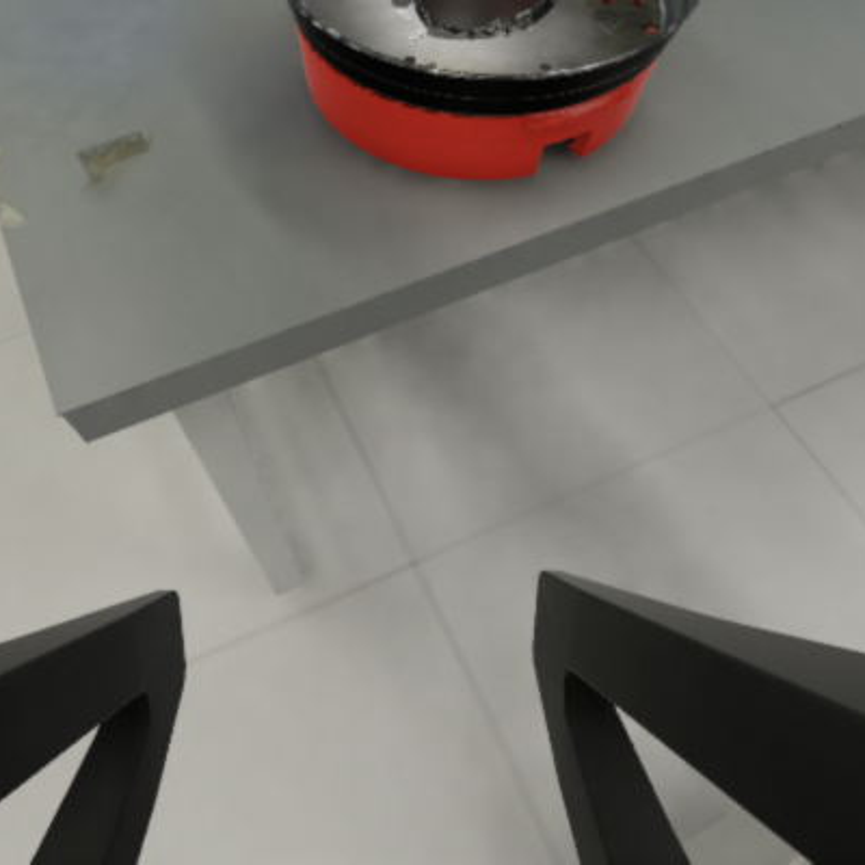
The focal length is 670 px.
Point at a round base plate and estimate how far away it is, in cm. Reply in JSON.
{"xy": [459, 102], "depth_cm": 33.5}
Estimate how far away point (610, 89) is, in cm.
34.6
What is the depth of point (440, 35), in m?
0.378
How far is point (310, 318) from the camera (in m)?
0.342
